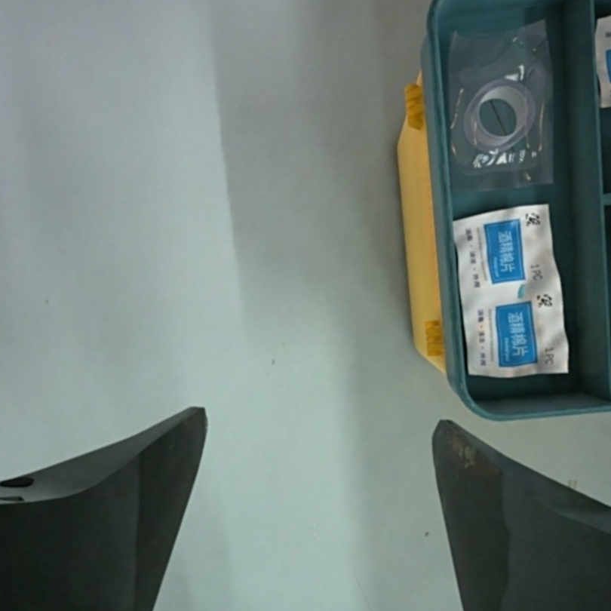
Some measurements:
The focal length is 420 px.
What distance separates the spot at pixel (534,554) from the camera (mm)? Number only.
75
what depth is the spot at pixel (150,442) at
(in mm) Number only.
103
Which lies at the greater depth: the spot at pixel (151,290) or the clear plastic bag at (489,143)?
spot at pixel (151,290)
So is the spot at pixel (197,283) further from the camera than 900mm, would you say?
no
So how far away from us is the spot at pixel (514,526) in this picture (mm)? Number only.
83
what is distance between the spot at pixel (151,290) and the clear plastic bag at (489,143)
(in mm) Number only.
312
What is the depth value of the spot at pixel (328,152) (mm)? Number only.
393
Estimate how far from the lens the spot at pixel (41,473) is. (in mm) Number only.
80
